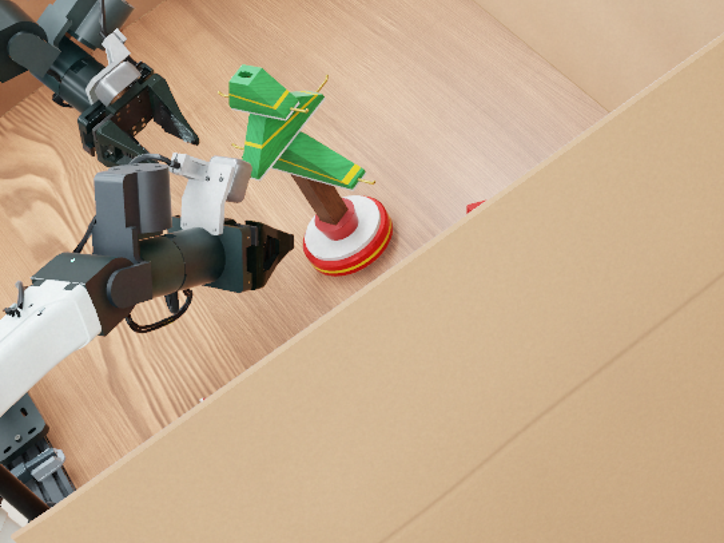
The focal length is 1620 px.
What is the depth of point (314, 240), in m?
1.92
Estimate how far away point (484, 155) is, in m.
1.95
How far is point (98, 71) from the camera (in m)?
1.76
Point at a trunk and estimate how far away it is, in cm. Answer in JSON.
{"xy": [326, 195], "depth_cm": 187.1}
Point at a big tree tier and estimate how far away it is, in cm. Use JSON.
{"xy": [333, 170], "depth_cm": 179.3}
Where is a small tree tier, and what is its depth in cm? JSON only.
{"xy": [250, 92], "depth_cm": 174.7}
